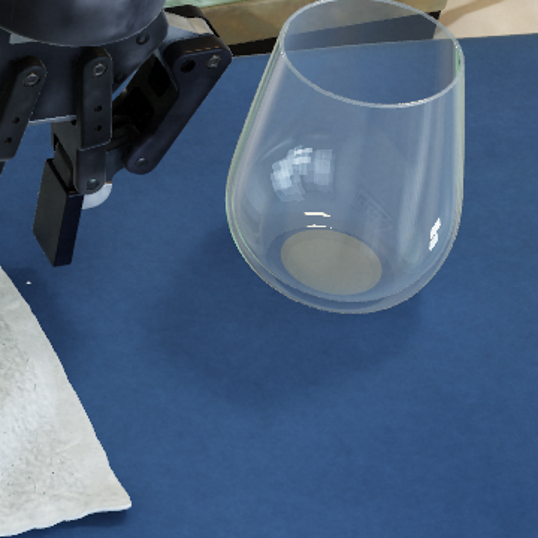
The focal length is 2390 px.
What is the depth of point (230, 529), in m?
0.810
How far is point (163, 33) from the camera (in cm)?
82.2
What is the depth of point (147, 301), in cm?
89.8
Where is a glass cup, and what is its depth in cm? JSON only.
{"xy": [317, 171], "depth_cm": 85.5}
